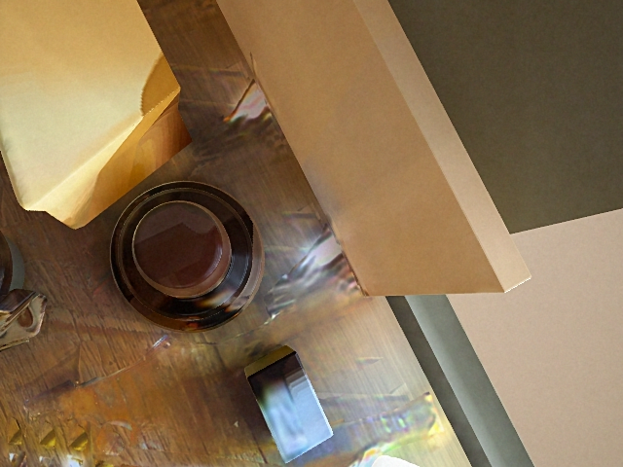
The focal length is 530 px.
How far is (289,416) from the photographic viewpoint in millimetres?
426

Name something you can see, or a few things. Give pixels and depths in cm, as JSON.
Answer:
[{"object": "box", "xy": [272, 372], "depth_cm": 42.9}, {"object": "dark brown stepped cylinder", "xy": [187, 253], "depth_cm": 36.8}]

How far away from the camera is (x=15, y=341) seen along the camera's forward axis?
16.83 inches

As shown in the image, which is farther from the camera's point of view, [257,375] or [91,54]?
[257,375]

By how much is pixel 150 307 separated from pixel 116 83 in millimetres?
183

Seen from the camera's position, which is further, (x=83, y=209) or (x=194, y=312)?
(x=194, y=312)

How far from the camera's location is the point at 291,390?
429mm

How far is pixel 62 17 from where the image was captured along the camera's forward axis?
1.168 feet

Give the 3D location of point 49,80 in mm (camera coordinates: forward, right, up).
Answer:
(342, -170, 100)

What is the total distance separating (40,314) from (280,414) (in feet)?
0.704

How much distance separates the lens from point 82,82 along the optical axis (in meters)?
0.353

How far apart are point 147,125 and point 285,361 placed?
0.706 feet

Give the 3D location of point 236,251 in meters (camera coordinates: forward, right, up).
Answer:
(0.449, -0.064, -0.015)

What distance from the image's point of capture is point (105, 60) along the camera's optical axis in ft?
1.196

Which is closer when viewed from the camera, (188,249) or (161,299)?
(188,249)

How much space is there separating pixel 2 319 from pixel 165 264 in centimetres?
15.2

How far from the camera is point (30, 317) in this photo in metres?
0.433

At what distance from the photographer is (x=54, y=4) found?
0.355 meters
